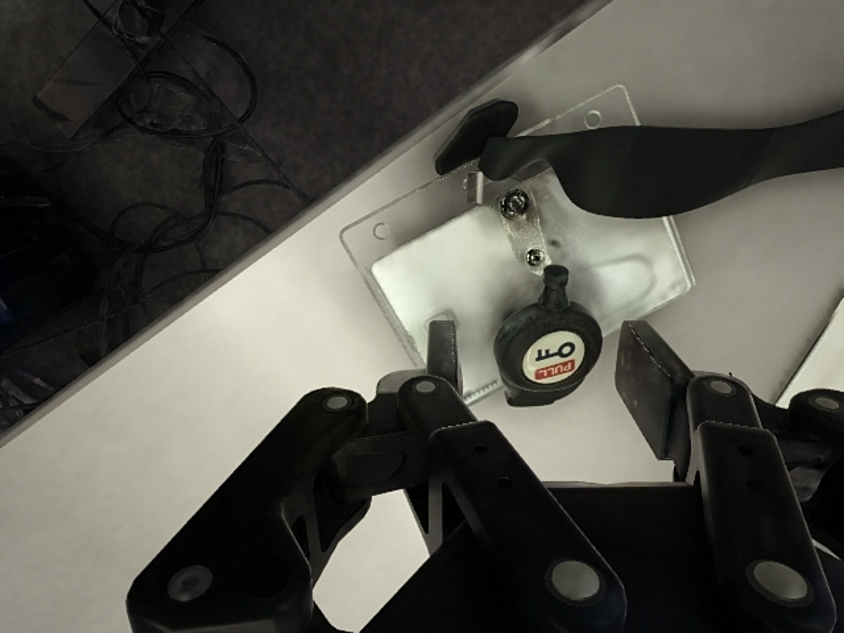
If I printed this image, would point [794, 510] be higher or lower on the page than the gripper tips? lower
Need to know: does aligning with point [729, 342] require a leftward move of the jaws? no
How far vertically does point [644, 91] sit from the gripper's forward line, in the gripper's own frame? up: 71 mm
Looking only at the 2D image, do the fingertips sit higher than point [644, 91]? no
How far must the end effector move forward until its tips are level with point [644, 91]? 18 mm
